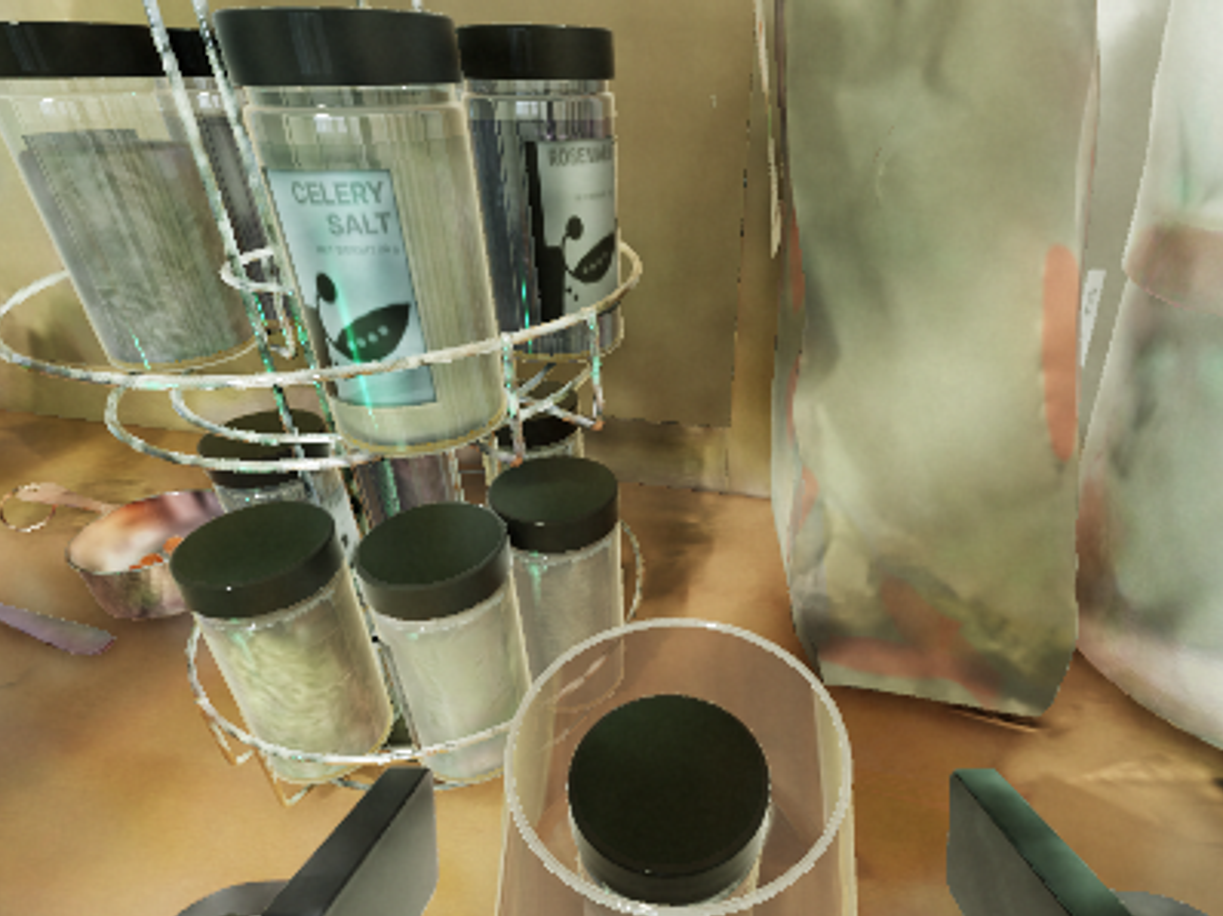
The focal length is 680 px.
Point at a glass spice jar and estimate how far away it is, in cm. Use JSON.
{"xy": [410, 284], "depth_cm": 14.5}
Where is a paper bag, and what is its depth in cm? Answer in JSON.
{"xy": [886, 115], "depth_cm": 19.2}
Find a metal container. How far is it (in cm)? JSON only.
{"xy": [115, 533], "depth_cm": 34.8}
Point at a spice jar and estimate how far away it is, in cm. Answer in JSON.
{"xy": [275, 619], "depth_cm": 19.8}
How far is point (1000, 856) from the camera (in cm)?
9.5
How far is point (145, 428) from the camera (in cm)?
49.3
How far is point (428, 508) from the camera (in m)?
0.219
